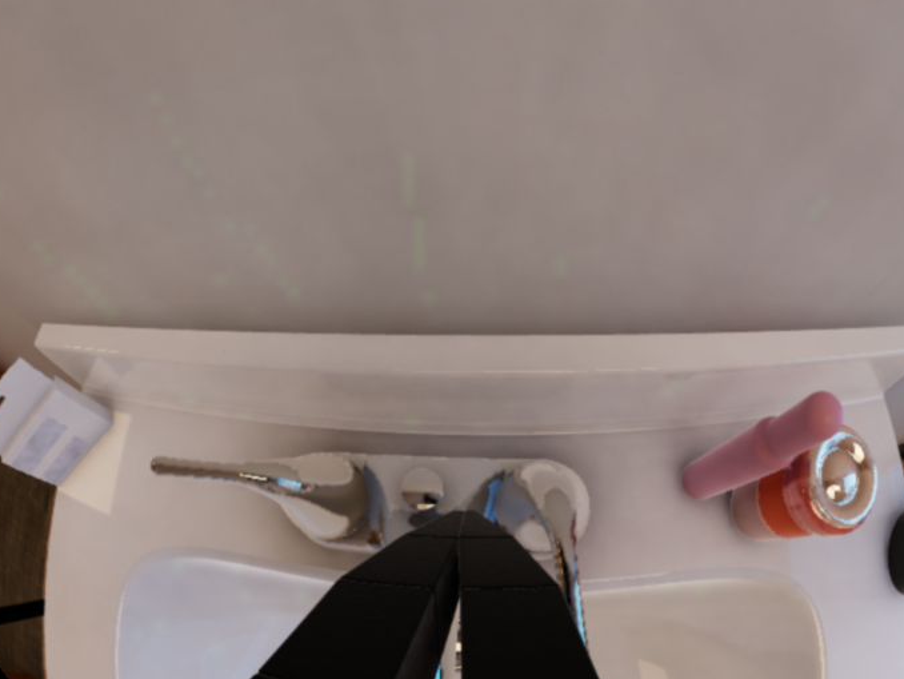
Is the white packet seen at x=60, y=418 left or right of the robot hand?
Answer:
Left.
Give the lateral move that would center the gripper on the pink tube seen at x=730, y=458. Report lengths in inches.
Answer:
4.1 in right.
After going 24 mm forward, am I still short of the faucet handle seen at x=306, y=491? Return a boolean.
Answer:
True
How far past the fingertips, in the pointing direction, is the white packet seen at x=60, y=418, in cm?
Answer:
~6.7 cm.
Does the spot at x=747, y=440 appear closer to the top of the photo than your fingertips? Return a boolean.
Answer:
True.
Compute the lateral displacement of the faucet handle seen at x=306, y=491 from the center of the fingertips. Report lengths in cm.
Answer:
6.5 cm left.
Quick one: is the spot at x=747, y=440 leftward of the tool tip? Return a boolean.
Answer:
False
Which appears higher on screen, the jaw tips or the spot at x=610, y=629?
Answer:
The jaw tips.
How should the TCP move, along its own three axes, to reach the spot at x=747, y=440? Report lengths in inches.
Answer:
4.2 in right / 0.4 in up / 1.6 in forward.
